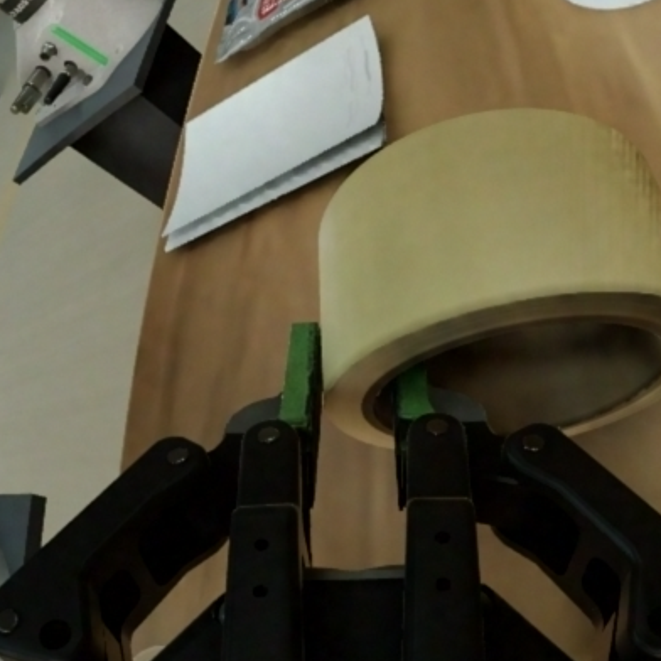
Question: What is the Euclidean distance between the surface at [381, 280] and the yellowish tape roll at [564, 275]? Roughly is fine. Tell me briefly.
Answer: Somewhere around 4 centimetres.

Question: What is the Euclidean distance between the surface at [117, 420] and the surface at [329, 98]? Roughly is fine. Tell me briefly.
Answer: Somewhere around 143 centimetres.

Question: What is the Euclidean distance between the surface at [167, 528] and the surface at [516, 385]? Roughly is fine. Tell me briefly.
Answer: Somewhere around 12 centimetres.

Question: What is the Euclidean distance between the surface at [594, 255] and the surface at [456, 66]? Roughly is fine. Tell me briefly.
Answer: Somewhere around 22 centimetres.

